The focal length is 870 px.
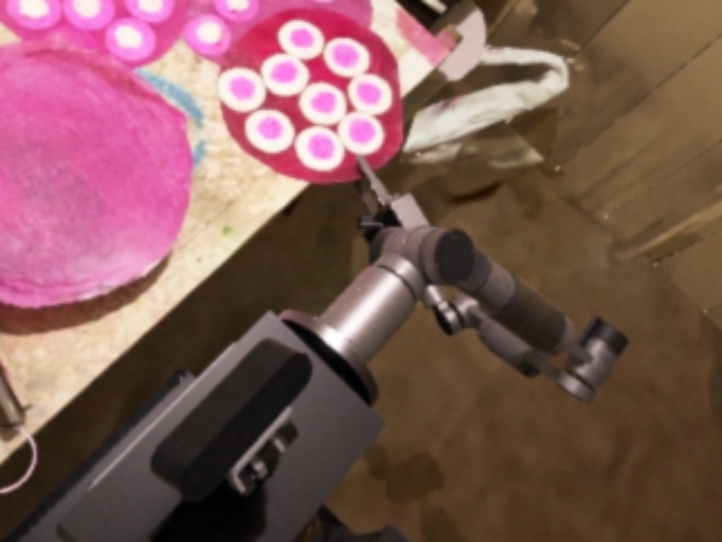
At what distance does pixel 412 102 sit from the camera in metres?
2.077

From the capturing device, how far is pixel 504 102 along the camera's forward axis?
6.569 ft

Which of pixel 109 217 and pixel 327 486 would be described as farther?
pixel 109 217

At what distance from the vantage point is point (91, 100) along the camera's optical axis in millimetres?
1324

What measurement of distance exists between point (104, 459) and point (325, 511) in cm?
44.5

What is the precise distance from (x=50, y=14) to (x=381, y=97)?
579 mm

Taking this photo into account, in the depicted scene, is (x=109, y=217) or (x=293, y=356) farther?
(x=109, y=217)

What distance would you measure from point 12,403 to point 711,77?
172.0 centimetres

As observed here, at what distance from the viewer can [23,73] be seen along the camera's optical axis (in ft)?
4.275

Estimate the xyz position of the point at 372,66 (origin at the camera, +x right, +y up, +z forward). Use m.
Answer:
(0.021, 0.384, 1.587)

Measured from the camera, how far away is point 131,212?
4.234 feet

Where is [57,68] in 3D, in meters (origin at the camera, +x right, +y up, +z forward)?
(-0.462, 0.311, 1.322)

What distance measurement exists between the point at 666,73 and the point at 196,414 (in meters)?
1.786

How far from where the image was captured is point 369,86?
1.567 m

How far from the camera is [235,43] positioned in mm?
1512

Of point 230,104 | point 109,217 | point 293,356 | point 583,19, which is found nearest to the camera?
point 293,356

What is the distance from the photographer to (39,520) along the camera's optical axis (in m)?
1.673
